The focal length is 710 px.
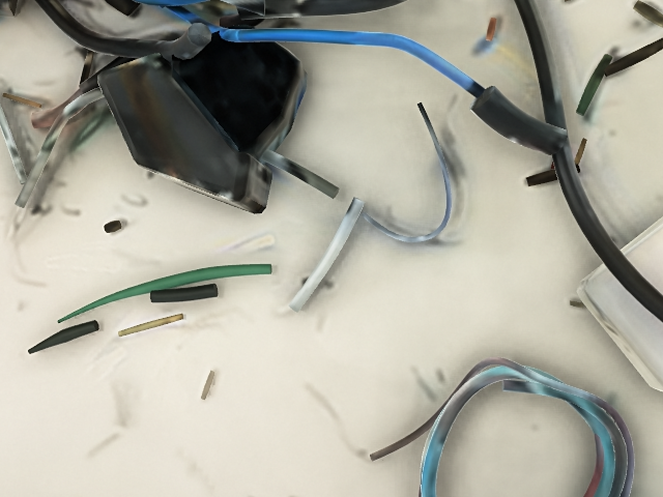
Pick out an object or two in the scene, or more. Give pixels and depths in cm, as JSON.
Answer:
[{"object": "black angular block", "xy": [204, 134], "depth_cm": 20.2}]

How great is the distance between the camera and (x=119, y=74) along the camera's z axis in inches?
7.81

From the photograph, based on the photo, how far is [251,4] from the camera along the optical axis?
0.608ft

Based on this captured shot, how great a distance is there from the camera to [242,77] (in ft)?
0.655

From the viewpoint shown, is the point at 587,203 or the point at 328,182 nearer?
the point at 587,203

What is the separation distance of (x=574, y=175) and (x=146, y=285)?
129 mm

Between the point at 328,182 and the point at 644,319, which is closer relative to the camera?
the point at 644,319

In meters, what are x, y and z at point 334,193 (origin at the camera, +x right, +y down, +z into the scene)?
(0.001, -0.016, 0.208)

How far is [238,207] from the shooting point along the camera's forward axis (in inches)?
8.67

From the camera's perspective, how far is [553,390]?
19.0cm

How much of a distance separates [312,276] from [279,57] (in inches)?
2.55

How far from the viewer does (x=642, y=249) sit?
186mm

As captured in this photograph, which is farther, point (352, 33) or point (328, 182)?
point (328, 182)

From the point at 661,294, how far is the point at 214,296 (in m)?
0.123

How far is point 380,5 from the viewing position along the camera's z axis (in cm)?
19.4

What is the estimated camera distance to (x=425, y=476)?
19.2 centimetres

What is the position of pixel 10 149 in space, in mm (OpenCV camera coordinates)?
(-104, -32, 226)

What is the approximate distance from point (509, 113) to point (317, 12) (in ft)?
0.201
